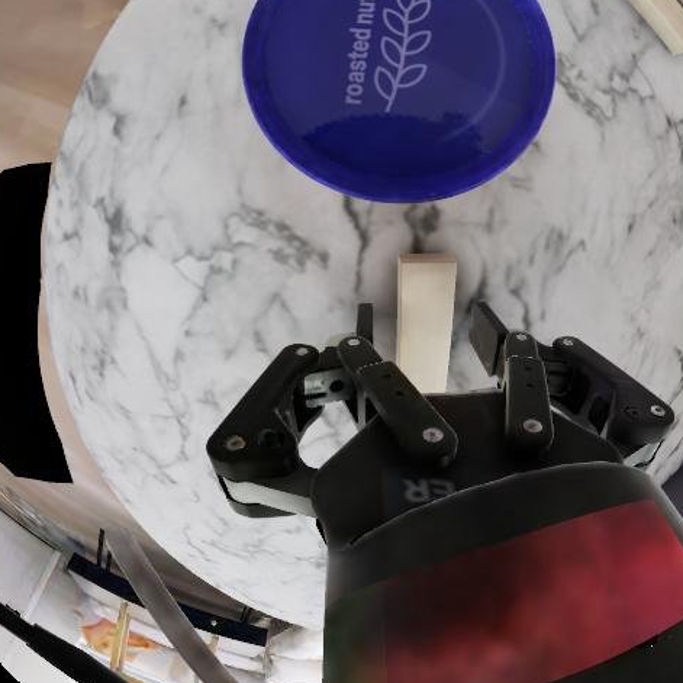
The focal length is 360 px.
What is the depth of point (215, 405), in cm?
19.7
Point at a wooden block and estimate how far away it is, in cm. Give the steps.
Position in the image: (422, 341)
Edges: (397, 322), (452, 323)
Apparent size = √((452 - 397)² + (323 - 322)²) = 55 px
Physical size ≈ 2.6 cm
Depth = focal length × physical size / apparent size = 360 × 2.6 / 55 = 17.0 cm
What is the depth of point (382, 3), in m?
0.070
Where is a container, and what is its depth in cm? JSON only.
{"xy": [382, 48], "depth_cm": 7.6}
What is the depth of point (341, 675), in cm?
2.9
